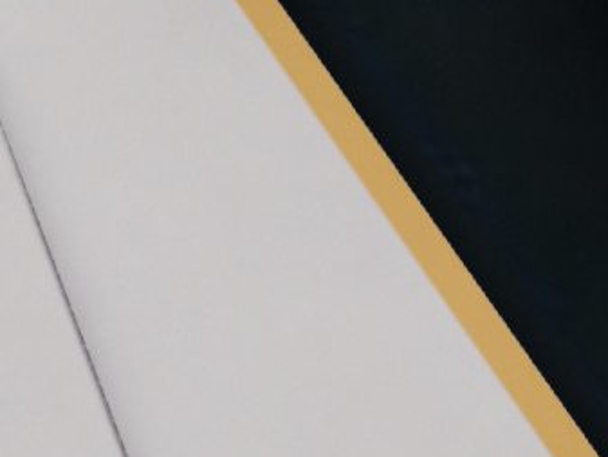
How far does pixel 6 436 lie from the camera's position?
0.351 meters

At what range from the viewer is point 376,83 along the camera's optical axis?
394 millimetres

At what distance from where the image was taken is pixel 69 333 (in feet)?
1.178

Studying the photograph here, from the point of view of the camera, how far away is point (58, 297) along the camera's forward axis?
0.362 meters

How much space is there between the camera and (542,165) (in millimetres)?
390

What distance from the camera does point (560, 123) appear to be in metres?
0.393

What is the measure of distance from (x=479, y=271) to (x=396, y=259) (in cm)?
2.1

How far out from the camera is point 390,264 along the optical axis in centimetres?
37.2

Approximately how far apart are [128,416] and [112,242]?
0.040m

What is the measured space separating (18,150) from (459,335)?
0.358 ft

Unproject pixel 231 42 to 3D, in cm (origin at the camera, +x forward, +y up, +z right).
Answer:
(38.8, 4.4, -1.7)

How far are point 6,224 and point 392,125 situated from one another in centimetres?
9.4

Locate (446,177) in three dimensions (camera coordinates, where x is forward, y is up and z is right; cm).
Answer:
(38.8, 1.2, 3.3)

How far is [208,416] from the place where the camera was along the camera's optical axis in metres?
0.359

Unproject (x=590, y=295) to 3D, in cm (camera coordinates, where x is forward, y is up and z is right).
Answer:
(38.1, -1.5, 6.5)

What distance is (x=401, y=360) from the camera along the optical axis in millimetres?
366
